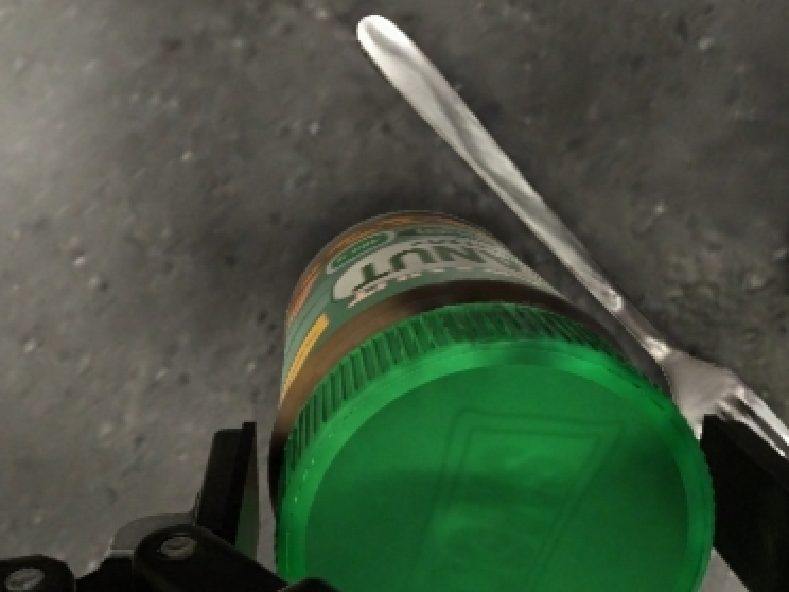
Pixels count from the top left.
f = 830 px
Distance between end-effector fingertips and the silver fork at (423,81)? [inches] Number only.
4.3

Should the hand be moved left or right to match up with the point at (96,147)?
left

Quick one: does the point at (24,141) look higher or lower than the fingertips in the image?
higher

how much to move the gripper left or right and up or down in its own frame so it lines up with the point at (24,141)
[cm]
left: 11.0 / up: 5.3

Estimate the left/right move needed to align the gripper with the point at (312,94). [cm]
left: 3.0

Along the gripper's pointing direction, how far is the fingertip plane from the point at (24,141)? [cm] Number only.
8.8

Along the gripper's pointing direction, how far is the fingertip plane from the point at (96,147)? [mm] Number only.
88

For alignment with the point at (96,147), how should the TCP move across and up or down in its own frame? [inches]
left: 3.6 / up: 2.0

